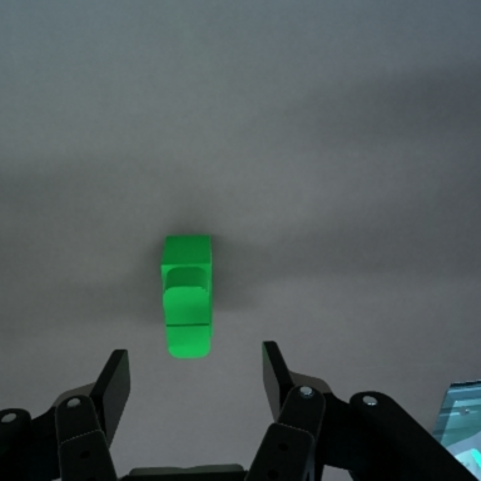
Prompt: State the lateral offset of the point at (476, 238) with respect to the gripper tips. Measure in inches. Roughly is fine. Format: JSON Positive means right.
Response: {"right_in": 8}

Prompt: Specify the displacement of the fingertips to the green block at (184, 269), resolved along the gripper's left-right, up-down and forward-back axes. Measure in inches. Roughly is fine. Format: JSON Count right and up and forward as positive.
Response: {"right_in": 0, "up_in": 1, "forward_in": 2}

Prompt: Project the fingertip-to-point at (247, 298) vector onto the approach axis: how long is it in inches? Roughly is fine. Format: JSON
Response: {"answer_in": 4}

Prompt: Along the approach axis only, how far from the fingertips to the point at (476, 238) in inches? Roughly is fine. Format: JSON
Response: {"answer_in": 4}

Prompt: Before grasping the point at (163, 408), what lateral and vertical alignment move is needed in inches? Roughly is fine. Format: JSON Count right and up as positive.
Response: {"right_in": -2, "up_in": -6}

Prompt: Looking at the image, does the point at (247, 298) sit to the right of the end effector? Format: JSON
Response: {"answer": true}

